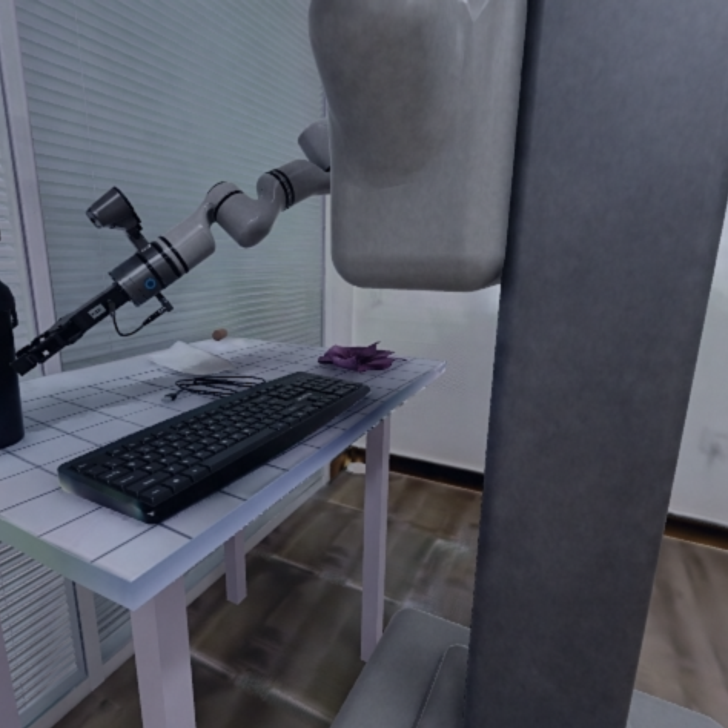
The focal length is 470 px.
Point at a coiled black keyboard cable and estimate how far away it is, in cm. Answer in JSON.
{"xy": [220, 381], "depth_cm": 82.6}
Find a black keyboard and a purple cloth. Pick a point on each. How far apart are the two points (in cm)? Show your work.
Black keyboard: at (157, 490), depth ≈ 42.0 cm
Purple cloth: at (381, 363), depth ≈ 96.5 cm
Difference across the image ≈ 28.3 cm
Depth difference = 96.5 − 42.0 = 54.5 cm
Distance = √(difference across the image² + depth difference²) = √(28.3² + 54.5²) = 61.4 cm
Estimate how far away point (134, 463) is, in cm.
46.8
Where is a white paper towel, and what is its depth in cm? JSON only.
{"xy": [188, 355], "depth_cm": 98.5}
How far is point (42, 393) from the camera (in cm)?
77.0
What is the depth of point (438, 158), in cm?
41.4
